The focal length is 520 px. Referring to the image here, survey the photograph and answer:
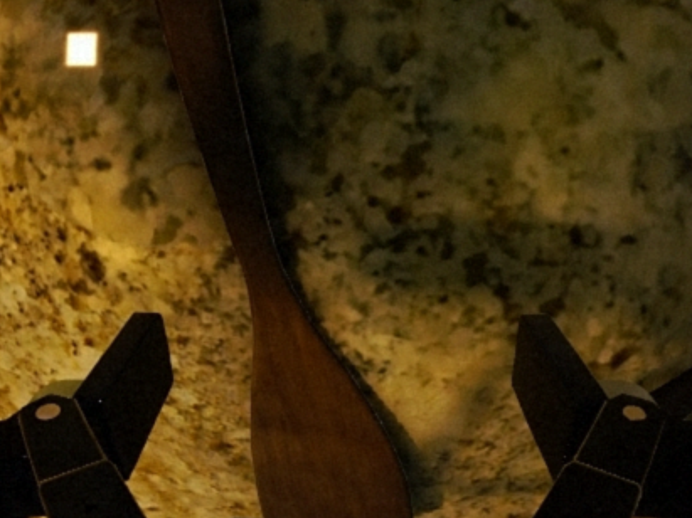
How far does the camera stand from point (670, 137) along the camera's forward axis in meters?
0.170

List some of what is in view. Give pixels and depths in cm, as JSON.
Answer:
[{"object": "dark wooden spatula", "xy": [320, 438], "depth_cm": 22.1}]

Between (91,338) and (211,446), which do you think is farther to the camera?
(211,446)

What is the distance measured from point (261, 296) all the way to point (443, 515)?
16.3cm

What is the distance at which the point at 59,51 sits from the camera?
0.546ft

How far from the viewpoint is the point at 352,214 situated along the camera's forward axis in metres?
0.189

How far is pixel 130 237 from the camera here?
0.645 ft

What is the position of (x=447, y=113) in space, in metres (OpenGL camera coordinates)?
(0.035, 0.051, -0.172)

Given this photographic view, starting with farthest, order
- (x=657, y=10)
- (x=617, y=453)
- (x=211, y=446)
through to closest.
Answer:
(x=211, y=446)
(x=657, y=10)
(x=617, y=453)

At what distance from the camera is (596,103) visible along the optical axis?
0.550 feet

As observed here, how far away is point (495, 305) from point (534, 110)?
79mm

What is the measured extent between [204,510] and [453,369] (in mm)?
166

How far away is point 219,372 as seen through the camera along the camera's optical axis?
0.725ft

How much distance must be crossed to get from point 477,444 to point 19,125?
25.1cm

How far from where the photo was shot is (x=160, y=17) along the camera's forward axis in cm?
14.9

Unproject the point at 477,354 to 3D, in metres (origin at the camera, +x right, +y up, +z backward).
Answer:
(0.055, -0.041, -0.212)

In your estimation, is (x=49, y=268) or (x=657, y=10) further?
(x=49, y=268)

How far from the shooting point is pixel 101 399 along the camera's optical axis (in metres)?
0.085
